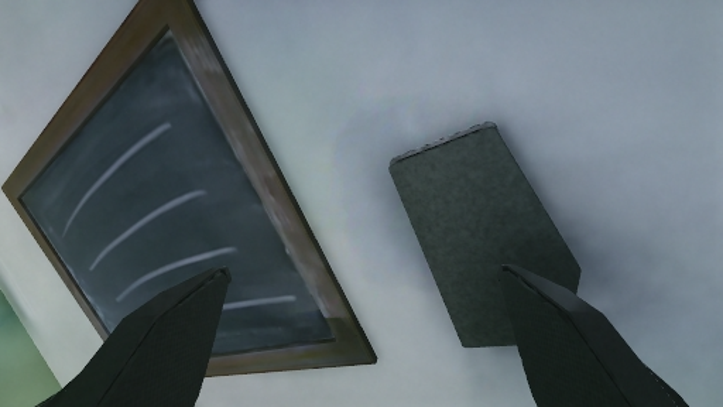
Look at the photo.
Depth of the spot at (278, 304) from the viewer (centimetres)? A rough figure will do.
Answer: 25
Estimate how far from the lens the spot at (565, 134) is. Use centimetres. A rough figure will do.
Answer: 14
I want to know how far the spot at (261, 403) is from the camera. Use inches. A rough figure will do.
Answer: 13
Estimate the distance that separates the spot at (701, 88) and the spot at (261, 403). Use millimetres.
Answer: 401
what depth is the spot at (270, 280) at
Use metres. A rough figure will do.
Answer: 0.25
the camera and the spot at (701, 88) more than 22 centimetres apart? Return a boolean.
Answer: false
